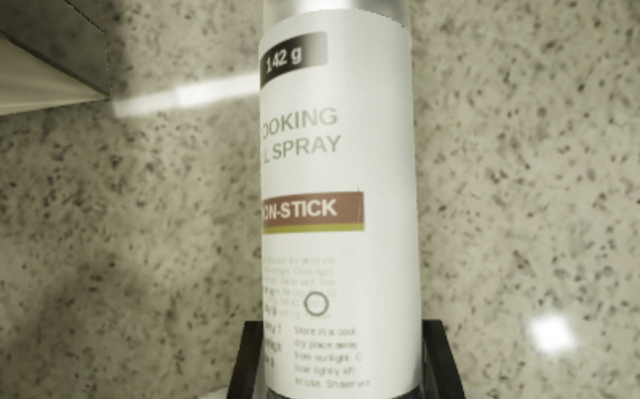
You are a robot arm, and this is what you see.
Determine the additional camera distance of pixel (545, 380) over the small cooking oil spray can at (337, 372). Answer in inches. About 2.5 inches
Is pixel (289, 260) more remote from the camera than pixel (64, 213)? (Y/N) N
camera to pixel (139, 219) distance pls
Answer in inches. About 7.2 inches
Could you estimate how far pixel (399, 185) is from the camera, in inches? About 4.5 inches
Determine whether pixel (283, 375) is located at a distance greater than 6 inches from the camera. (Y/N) N
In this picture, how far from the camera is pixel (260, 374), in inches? About 4.5 inches
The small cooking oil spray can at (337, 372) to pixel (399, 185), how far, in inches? About 2.2 inches
